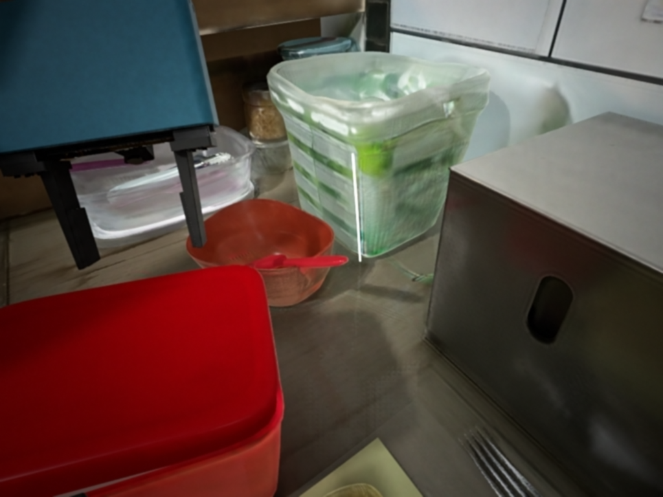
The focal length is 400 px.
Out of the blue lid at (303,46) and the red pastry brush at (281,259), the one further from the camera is the blue lid.
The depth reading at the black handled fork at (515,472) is 27 cm.
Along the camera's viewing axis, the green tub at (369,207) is 39 cm out.
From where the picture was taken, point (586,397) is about 23 cm away.
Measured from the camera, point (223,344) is 21 cm away.
